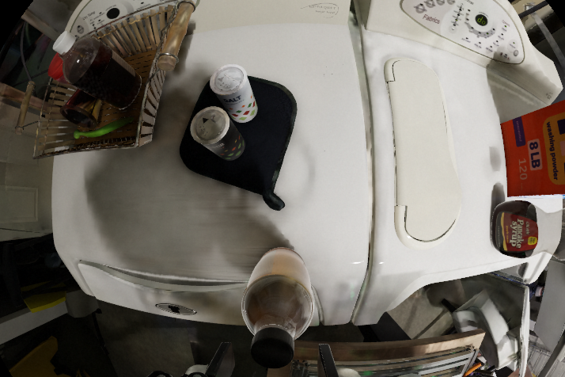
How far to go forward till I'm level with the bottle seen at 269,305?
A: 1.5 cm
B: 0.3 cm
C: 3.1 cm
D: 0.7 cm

C: 3.1 cm

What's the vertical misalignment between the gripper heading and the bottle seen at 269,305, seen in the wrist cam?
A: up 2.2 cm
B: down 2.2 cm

A: up 2.2 cm

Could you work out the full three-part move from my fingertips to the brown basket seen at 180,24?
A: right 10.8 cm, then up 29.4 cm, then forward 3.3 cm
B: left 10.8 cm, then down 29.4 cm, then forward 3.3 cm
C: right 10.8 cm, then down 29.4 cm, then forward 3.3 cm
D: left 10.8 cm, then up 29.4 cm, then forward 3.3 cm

D: left 10.8 cm, then up 29.4 cm, then forward 3.3 cm

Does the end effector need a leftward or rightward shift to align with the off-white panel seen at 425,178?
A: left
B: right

B: right

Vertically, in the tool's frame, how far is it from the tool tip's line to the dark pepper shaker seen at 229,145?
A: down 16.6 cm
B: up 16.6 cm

B: up 16.6 cm

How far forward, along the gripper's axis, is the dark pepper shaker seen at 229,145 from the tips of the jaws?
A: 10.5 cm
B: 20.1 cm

A: 10.5 cm

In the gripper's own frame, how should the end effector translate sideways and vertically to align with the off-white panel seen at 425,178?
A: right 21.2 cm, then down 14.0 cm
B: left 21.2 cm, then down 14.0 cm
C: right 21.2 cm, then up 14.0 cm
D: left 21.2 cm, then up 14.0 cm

C: right 21.2 cm, then up 14.0 cm

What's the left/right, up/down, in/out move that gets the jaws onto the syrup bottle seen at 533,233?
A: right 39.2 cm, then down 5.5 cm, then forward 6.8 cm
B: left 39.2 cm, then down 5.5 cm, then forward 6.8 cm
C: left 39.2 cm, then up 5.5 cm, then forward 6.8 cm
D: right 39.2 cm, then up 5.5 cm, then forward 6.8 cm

D: right 39.2 cm, then up 5.5 cm, then forward 6.8 cm

